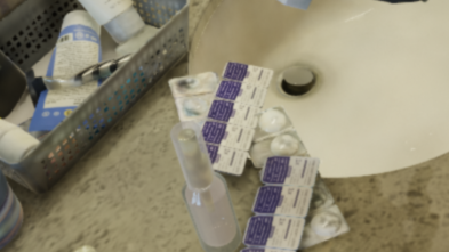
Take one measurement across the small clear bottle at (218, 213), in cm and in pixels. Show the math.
Physical size: about 3.2 cm
Edge pixels: (191, 222), (234, 209)
Apparent size = sqrt((234 - 191)^2 + (222 - 209)^2) = 45 px
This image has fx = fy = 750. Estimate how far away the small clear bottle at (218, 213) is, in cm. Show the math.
Depth = focal length * physical size / apparent size = 750 * 3.2 / 45 = 53.3 cm
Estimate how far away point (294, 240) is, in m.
0.57
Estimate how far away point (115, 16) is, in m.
0.72
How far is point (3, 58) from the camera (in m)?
0.69
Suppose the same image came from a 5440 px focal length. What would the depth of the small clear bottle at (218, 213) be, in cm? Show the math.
Depth = focal length * physical size / apparent size = 5440 * 3.2 / 45 = 386.8 cm
